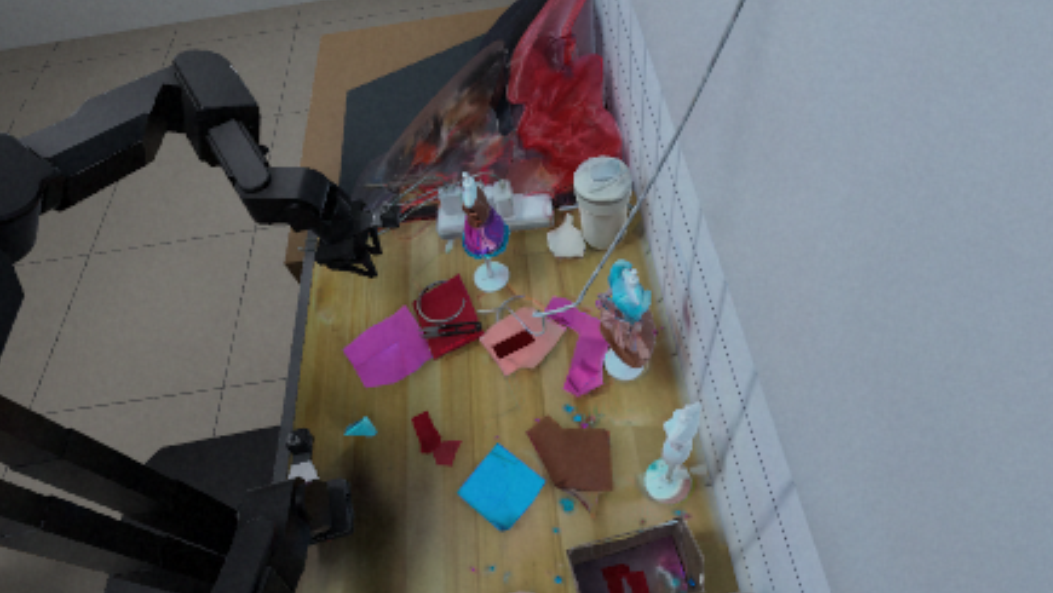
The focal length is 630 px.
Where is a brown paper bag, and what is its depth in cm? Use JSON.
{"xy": [664, 567], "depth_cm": 81.3}
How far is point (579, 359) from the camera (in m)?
1.005
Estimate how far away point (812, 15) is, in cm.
37.3
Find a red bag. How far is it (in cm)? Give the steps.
Pixel: (553, 119)
Opposite edges: (506, 88), (602, 70)
Apparent size = sqrt((602 - 506)**2 + (88 - 70)**2) = 98 px
Physical size ~ 20.2 cm
Depth = focal length * physical size / apparent size = 630 * 20.2 / 98 = 129.9 cm
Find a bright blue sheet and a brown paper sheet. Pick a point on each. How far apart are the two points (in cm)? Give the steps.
Bright blue sheet: pixel (509, 499), depth ~ 89.1 cm
Brown paper sheet: pixel (579, 473), depth ~ 90.1 cm
Difference in the image plane ~ 10.5 cm
Depth difference = 90.1 - 89.1 = 1.0 cm
Distance = sqrt(difference in the image plane**2 + depth difference**2) = sqrt(10.5**2 + 1.0**2) = 10.5 cm
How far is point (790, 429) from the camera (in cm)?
52.0
